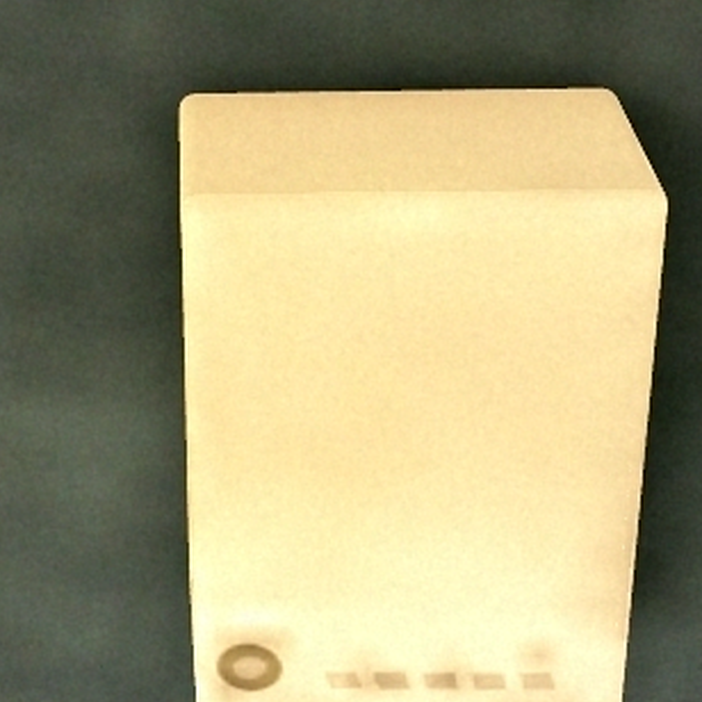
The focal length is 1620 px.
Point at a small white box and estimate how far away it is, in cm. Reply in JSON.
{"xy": [502, 251], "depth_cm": 16.9}
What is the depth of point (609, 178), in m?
0.169
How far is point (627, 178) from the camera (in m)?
0.169
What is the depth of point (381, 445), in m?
0.181
